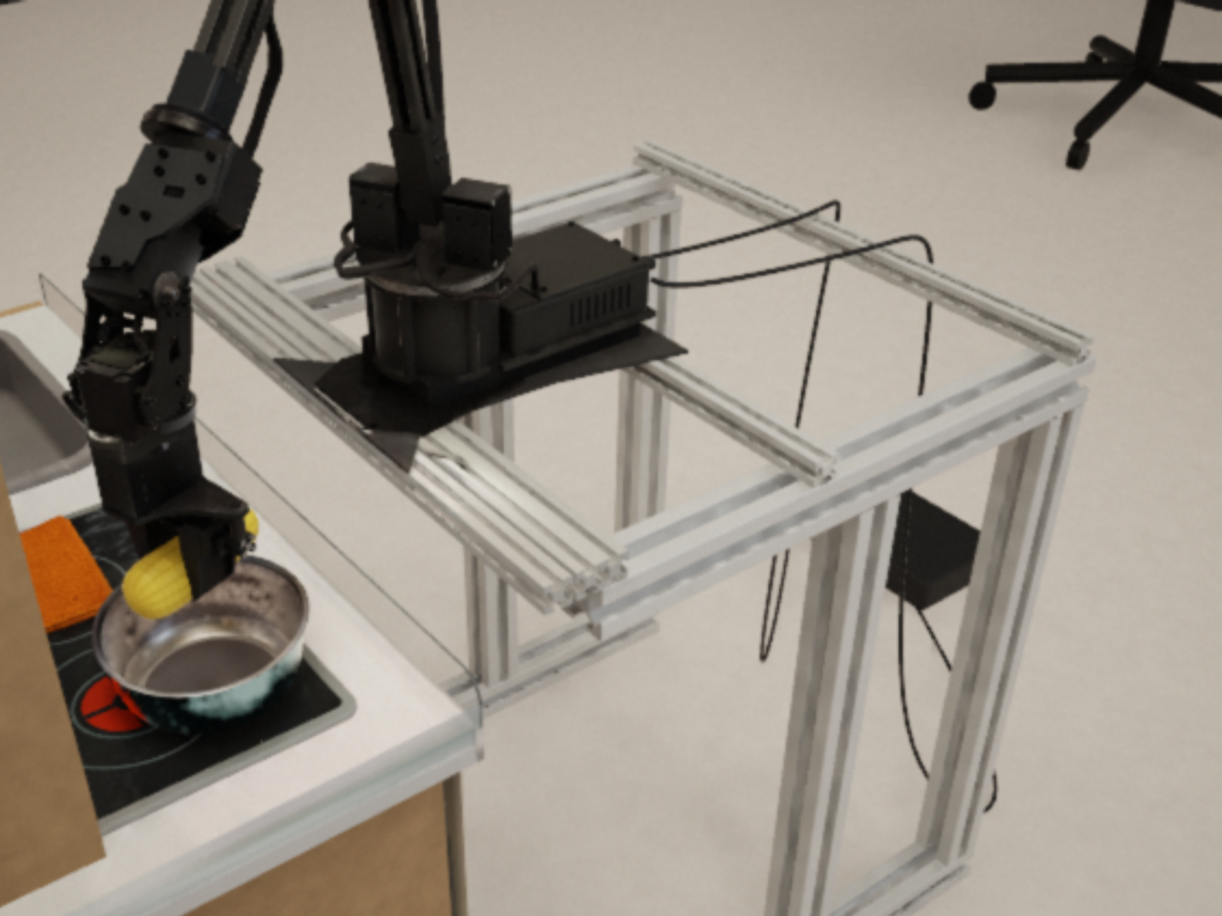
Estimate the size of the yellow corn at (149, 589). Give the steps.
True span ≈ 3.3 cm
Opposite edges: (128, 603), (184, 568)
Span in pixels = √((184 - 128)² + (603 - 568)²) = 66 px
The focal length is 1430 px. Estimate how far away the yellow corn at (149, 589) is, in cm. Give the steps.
Depth = focal length × true span / span in pixels = 1430 × 3.3 / 66 = 71.5 cm
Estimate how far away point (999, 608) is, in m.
1.154
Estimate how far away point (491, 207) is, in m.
0.878
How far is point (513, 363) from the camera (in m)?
0.955
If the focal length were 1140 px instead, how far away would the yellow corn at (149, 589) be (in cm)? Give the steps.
Depth = focal length × true span / span in pixels = 1140 × 3.3 / 66 = 57.0 cm
